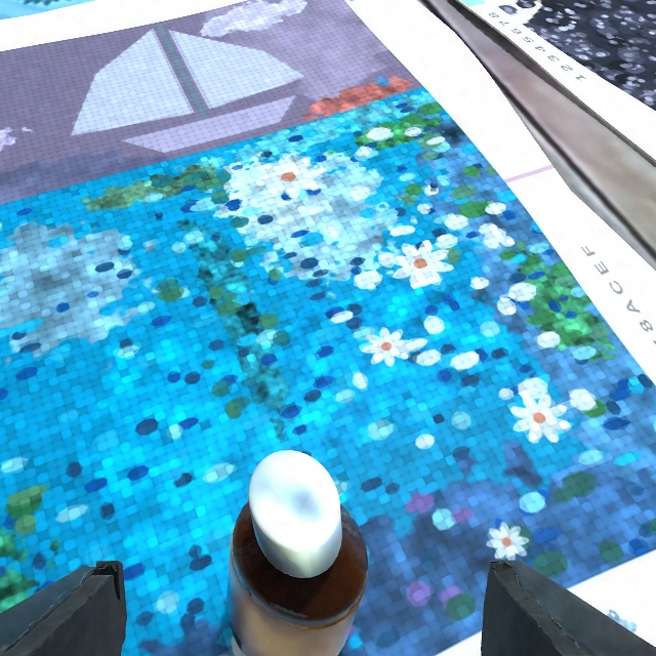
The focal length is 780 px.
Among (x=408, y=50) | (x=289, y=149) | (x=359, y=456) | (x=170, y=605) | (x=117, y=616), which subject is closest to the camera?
(x=117, y=616)

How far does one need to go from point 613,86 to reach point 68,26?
229 millimetres

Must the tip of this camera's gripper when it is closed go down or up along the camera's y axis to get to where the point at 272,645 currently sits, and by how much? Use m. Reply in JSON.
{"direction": "down", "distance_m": 0.028}

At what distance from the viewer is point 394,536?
19.0cm

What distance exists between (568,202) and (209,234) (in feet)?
0.401

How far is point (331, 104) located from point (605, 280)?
0.411 ft

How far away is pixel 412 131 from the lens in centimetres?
28.9

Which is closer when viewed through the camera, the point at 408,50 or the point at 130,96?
the point at 130,96

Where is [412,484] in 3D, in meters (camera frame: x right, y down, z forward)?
(0.022, 0.040, 0.199)

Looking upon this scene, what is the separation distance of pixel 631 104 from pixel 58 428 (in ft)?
0.790

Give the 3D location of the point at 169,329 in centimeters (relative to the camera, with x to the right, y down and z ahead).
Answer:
(-4.7, 0.0, 22.9)

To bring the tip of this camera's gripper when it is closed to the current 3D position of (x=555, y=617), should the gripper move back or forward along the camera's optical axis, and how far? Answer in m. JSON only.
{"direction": "back", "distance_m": 0.023}

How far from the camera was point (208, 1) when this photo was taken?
34.7cm

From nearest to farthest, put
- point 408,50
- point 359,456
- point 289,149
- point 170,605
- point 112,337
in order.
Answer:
point 170,605, point 359,456, point 112,337, point 289,149, point 408,50

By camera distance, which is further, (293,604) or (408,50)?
(408,50)

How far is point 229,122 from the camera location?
0.959 feet

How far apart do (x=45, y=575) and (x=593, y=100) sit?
255mm

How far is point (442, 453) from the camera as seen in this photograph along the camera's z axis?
20.4 cm

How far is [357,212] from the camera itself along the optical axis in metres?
0.262

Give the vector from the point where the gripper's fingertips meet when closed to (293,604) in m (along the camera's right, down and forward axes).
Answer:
(-0.003, 0.016, 0.045)

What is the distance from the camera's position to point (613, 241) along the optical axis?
25.3 cm

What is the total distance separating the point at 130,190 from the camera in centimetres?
26.8

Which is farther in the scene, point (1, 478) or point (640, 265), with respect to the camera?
point (640, 265)

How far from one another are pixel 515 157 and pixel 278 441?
0.470 feet

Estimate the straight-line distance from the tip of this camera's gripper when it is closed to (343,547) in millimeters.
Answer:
47

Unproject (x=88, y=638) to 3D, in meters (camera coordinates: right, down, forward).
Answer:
(-0.026, 0.033, 0.083)

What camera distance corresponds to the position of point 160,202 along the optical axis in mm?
264
